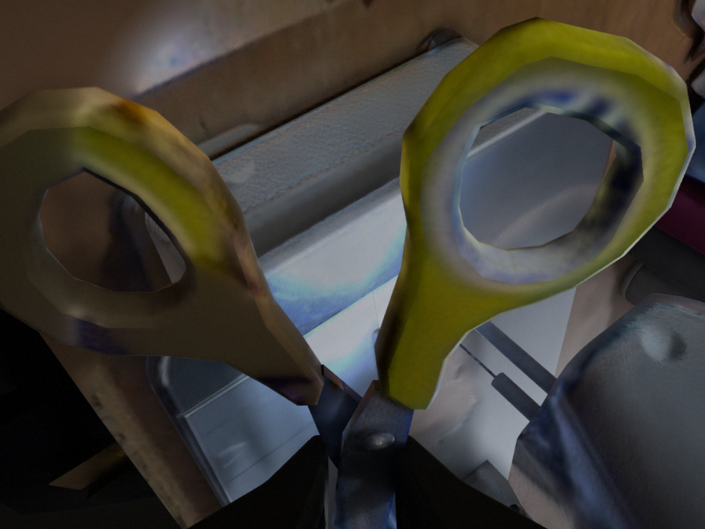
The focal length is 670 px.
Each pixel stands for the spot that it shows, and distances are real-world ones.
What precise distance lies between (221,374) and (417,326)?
4.47 inches

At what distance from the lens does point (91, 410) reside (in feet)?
2.628

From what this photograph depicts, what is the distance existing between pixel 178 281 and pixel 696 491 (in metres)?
0.119

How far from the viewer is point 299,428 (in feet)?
0.780

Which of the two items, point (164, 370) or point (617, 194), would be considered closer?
point (617, 194)

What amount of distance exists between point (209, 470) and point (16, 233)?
159 millimetres

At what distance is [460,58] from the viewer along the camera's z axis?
0.850 ft

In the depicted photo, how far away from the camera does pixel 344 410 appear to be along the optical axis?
0.118m

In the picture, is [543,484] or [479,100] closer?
[479,100]

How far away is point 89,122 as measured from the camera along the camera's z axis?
0.219 ft

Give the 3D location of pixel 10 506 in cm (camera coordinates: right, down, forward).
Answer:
(-43.2, 30.6, 85.3)

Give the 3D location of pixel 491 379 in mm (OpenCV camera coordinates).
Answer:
(67, 55, 325)

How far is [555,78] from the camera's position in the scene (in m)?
0.065

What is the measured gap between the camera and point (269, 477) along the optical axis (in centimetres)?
24.5

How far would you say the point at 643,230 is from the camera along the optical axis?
8.3cm

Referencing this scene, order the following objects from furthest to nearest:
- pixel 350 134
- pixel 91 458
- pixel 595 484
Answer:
pixel 91 458, pixel 350 134, pixel 595 484

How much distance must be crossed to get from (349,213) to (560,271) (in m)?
0.110
